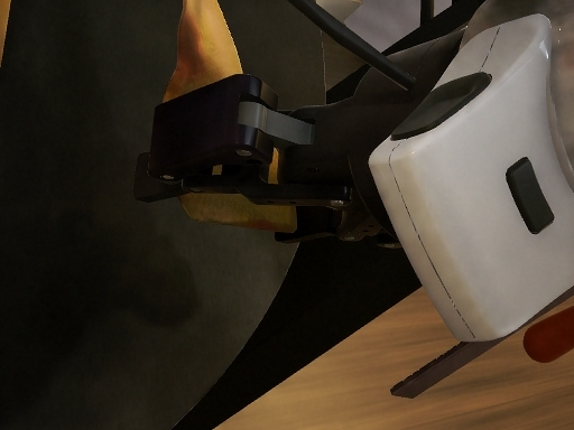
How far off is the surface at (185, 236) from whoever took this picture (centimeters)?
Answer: roughly 56.0 centimeters
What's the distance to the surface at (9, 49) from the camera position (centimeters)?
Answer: roughly 54.7 centimeters
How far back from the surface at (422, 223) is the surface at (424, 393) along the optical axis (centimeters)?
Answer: roughly 167.3 centimeters
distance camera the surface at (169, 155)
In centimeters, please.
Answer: roughly 40.5 centimeters
